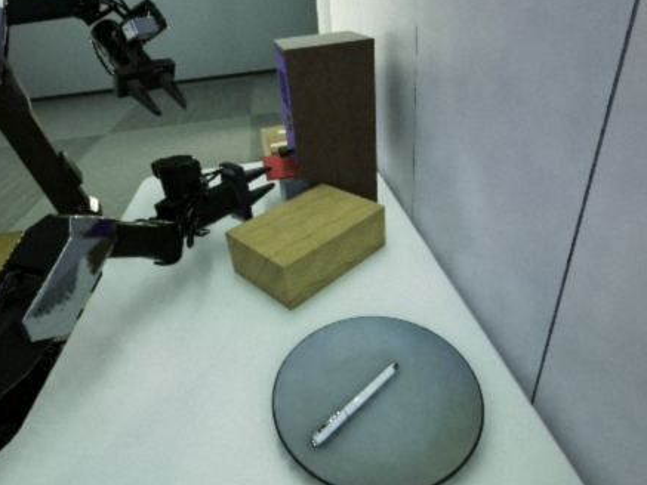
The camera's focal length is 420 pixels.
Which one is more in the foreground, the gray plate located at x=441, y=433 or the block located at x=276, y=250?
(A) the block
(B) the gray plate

B

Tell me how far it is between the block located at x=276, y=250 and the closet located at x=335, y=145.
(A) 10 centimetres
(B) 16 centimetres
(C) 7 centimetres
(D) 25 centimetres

D

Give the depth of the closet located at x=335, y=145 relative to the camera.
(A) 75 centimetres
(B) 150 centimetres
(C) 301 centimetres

A

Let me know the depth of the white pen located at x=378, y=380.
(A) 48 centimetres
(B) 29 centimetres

A

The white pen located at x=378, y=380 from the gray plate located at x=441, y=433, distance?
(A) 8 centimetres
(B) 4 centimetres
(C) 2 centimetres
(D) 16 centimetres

A

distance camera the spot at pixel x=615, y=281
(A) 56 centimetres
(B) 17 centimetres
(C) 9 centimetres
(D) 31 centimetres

D

